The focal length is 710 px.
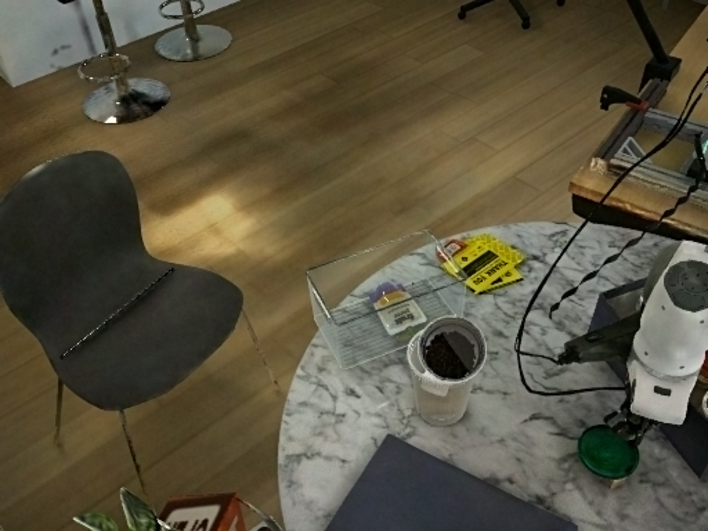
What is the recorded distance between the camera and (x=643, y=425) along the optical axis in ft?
3.363

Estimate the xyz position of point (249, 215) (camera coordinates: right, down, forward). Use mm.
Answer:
(-406, -196, 2757)

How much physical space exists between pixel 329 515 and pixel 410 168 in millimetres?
2038

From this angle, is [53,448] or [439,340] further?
[53,448]

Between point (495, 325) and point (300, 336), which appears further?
point (300, 336)

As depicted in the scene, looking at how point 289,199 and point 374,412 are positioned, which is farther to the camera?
point 289,199

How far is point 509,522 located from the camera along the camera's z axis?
3.357ft

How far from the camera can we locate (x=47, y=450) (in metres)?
2.035

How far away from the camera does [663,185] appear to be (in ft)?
4.920

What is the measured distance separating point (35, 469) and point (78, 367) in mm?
511

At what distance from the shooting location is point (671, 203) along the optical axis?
58.13 inches

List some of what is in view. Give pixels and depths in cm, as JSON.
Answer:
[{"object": "potted plant", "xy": [140, 516], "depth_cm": 74.2}, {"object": "green lid", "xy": [618, 463], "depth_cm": 106.9}, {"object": "grey chair", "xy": [90, 302], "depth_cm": 183.8}, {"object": "yellow packet", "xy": [499, 256], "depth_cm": 144.9}, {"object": "clear container", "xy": [392, 263], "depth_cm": 135.3}]

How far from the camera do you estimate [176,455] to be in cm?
200.4

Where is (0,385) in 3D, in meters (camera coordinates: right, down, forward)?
(-1.101, 0.373, 2.211)

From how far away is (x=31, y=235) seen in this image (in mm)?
1649

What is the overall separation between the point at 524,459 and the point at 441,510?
17.2 cm

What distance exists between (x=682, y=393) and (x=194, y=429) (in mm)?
1492

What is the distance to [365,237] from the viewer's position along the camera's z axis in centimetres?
263.6
